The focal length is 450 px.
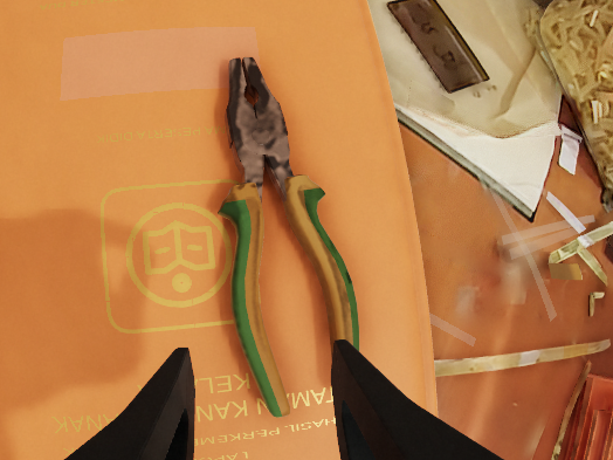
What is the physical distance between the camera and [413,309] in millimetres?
236

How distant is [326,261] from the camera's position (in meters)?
0.207

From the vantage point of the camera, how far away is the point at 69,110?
0.660 ft

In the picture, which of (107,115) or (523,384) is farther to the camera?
(523,384)

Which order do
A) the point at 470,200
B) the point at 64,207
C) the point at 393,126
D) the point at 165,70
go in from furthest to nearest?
1. the point at 470,200
2. the point at 393,126
3. the point at 165,70
4. the point at 64,207

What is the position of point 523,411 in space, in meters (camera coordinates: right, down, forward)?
(0.149, 0.120, 0.265)

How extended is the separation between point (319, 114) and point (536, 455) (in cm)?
27.0

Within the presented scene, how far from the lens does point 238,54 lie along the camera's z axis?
0.231m

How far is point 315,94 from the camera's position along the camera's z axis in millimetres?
240

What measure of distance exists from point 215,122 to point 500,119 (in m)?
0.201

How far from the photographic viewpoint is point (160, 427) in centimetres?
7.0

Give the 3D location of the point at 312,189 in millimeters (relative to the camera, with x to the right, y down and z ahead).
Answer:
(3, -19, 213)

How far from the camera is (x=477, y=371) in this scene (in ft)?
0.843

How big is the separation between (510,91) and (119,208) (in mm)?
283

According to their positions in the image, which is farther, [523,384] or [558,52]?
[558,52]

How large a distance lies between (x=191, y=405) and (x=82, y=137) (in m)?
0.159

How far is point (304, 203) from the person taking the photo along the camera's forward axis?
210 millimetres
